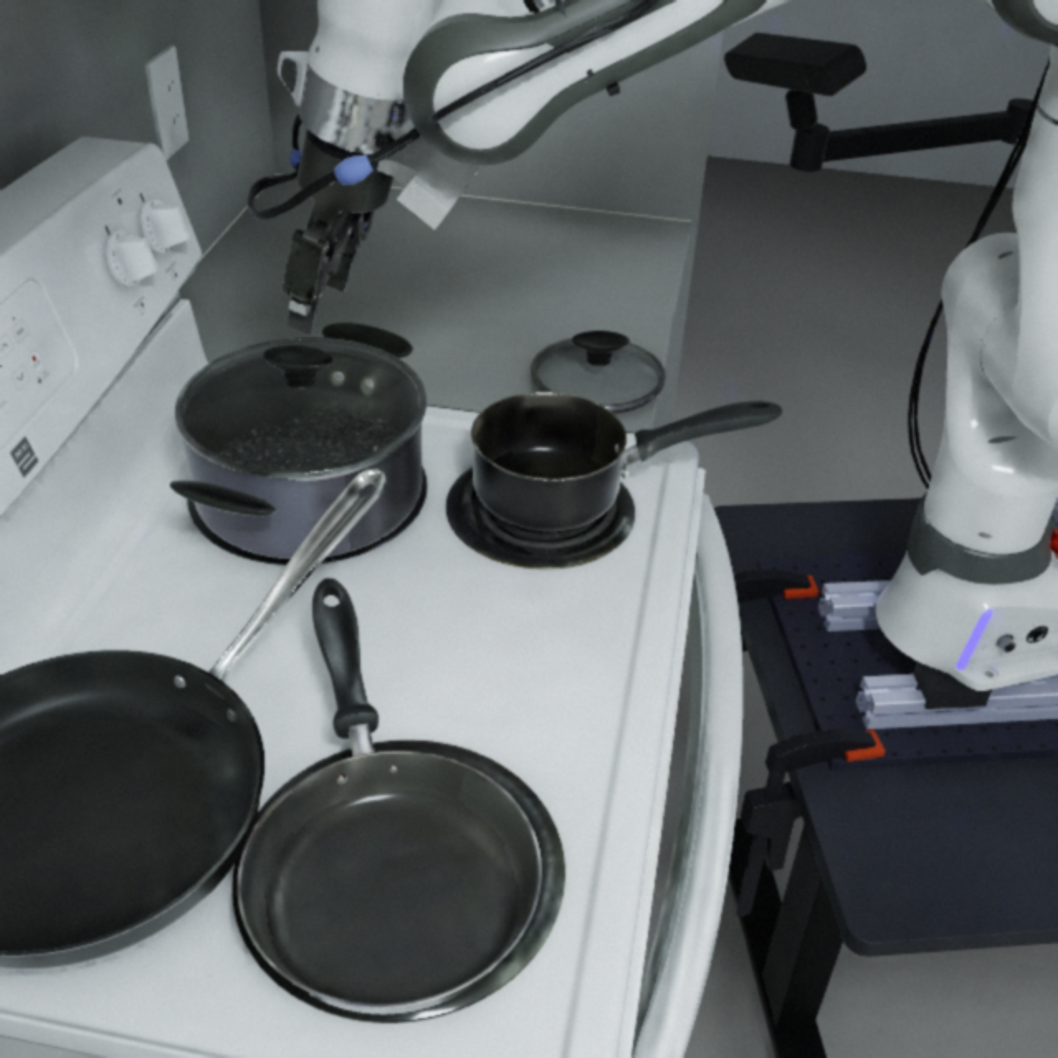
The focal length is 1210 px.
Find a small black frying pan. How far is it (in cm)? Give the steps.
Pixel: (359, 857)
Opposite edges: (239, 909), (434, 754)
Size in pixels = sqrt((434 - 239)**2 + (909 - 754)**2) = 249 px
True size ~ 17.8 cm
Distance = focal length * true size / size in pixels = 1210 * 17.8 / 249 = 86.5 cm
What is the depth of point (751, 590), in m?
1.34
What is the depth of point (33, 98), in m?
1.17
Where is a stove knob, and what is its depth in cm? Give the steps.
Pixel: (166, 225)
Opposite edges: (153, 200), (171, 249)
Size in pixels = sqrt((171 - 153)**2 + (249 - 200)**2) = 52 px
True size ~ 4.9 cm
Distance = focal length * true size / size in pixels = 1210 * 4.9 / 52 = 114.0 cm
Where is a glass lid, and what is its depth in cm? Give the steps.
Pixel: (290, 402)
Opposite edges: (175, 409), (426, 409)
Size in pixels = 426 - 175 = 251 px
True size ~ 22.9 cm
Distance = focal length * true size / size in pixels = 1210 * 22.9 / 251 = 110.4 cm
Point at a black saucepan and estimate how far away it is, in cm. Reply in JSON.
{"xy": [521, 445], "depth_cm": 125.2}
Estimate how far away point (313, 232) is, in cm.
96.0
